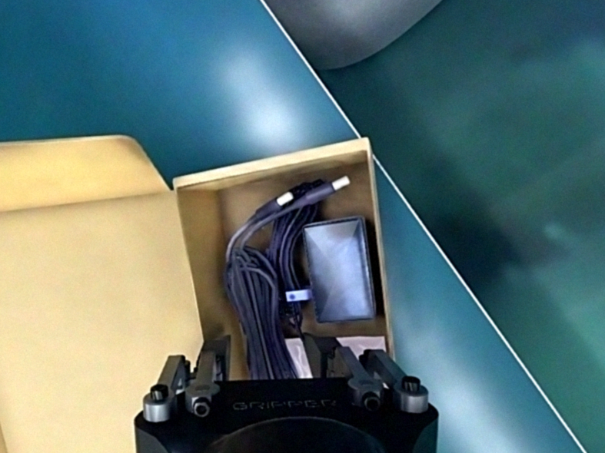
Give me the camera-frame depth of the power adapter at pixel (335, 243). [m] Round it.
about 0.21 m
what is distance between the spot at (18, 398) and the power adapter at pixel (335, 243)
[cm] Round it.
about 17 cm
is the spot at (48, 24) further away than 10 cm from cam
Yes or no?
yes
